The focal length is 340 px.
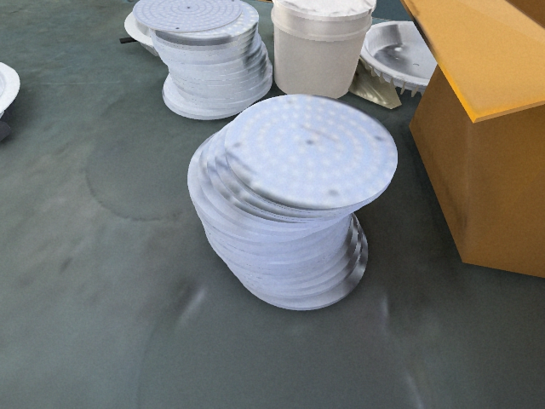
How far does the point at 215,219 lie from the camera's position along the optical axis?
0.201 m

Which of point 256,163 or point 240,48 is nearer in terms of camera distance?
point 256,163

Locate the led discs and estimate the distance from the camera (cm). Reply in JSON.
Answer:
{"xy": [316, 235], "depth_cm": 20.7}

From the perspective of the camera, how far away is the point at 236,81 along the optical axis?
0.341 metres

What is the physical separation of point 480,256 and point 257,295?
0.170 m

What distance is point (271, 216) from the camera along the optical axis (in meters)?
0.190

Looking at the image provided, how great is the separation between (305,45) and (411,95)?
15.2 cm

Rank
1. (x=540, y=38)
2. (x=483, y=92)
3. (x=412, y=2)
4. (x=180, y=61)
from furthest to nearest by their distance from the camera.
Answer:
(x=180, y=61)
(x=412, y=2)
(x=540, y=38)
(x=483, y=92)

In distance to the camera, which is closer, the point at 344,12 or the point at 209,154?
the point at 209,154

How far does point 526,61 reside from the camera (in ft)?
0.545

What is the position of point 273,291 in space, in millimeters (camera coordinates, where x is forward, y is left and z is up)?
(230, -1, -59)

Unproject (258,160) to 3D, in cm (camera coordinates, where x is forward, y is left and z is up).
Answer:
(20.6, 0.8, 2.7)

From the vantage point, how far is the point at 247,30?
324mm

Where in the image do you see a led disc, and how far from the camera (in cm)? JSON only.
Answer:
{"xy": [220, 35], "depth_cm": 31.5}

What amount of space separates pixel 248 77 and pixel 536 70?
0.811ft

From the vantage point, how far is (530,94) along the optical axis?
14.9 cm

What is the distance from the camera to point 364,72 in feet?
1.404

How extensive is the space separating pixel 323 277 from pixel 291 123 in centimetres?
10.7

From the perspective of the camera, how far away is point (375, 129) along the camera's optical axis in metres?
0.229
